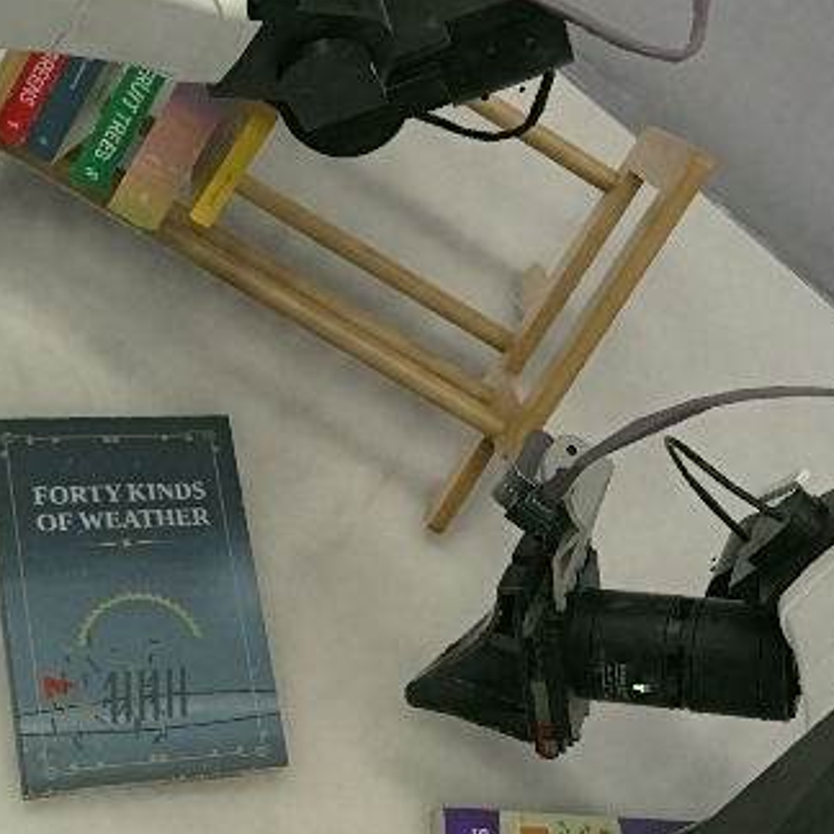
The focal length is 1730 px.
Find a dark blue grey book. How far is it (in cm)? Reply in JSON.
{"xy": [99, 539], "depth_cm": 95.8}
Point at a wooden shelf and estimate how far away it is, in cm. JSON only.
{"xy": [539, 297], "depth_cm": 108.5}
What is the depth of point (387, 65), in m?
0.684
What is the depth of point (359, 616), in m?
1.022
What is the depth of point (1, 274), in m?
1.014
